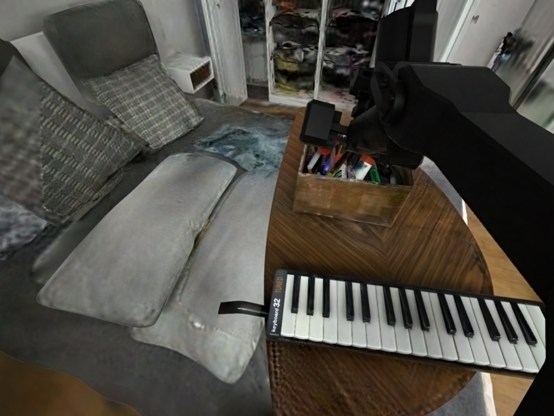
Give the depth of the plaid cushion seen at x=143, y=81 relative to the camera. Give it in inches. 55.0
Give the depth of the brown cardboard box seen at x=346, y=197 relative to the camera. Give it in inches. 17.9
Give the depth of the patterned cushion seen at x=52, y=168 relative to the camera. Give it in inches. 37.8
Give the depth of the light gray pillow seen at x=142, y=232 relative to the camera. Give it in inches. 28.6
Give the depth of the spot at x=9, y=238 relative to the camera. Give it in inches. 39.9
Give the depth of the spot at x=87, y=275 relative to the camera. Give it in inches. 25.8
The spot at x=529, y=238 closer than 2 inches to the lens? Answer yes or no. No
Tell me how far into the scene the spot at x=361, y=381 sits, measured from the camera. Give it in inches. 13.2
